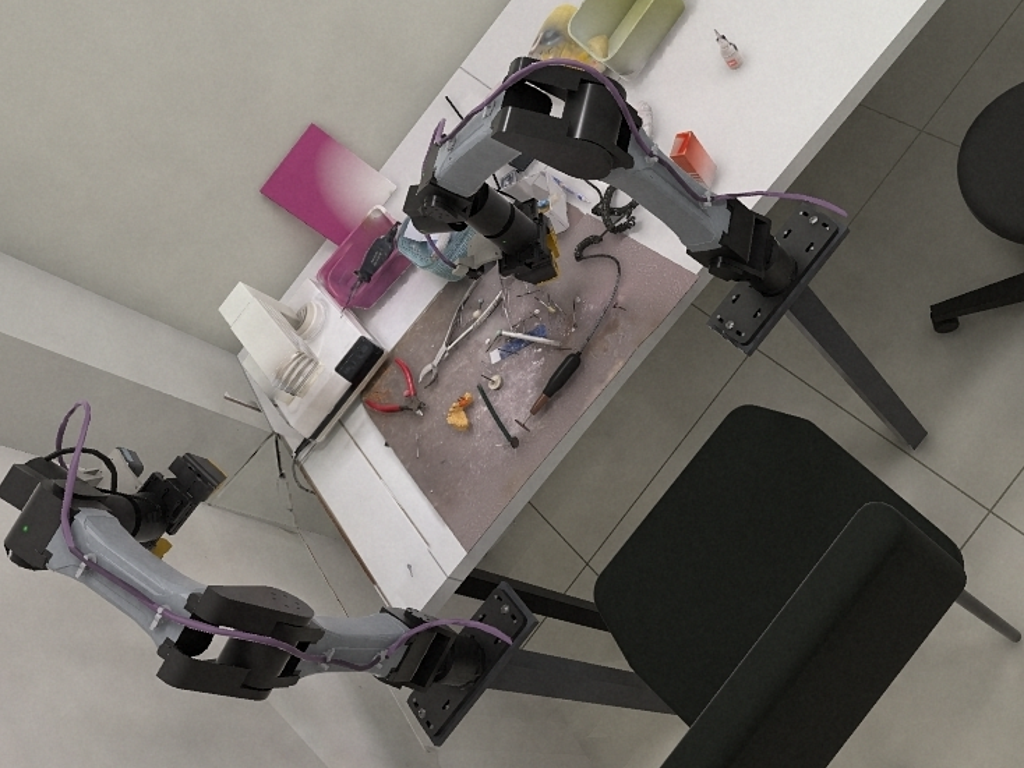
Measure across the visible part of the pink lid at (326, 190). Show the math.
Actual size ~ 14.9 cm
Endpoints: (304, 221), (354, 154)
Size in the image = sqrt((354 - 304)**2 + (221 - 154)**2) = 84 px
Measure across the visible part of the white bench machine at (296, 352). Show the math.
Actual size ~ 27.0 cm
Endpoints: (235, 287), (347, 407)
Size in the image = sqrt((347 - 235)**2 + (407 - 287)**2) = 164 px
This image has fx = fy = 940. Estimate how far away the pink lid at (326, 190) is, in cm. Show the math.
Distance = focal length * actual size / size in the image = 940 * 14.9 / 84 = 166.7 cm
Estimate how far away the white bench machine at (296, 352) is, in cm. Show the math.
Distance = focal length * actual size / size in the image = 940 * 27.0 / 164 = 154.8 cm
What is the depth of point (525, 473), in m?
1.338
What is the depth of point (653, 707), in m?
1.644
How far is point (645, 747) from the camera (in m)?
1.846
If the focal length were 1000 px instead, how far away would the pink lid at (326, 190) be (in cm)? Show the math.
Distance = focal length * actual size / size in the image = 1000 * 14.9 / 84 = 177.4 cm
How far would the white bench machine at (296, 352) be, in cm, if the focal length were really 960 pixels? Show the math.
Distance = focal length * actual size / size in the image = 960 * 27.0 / 164 = 158.0 cm
